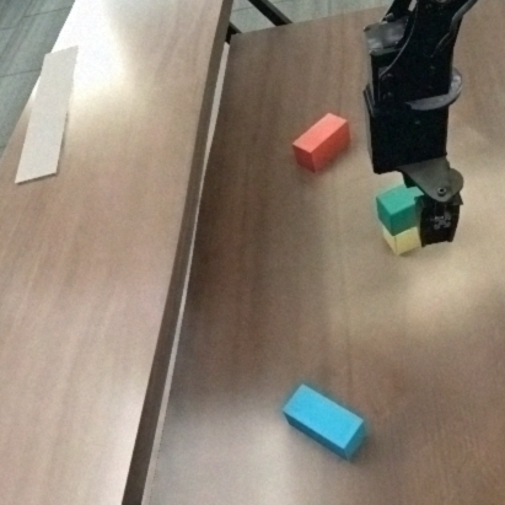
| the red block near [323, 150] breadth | 39 millimeters. |
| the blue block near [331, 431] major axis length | 64 millimeters. |
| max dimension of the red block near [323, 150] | 71 millimeters. |
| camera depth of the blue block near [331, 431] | 423 millimeters. |
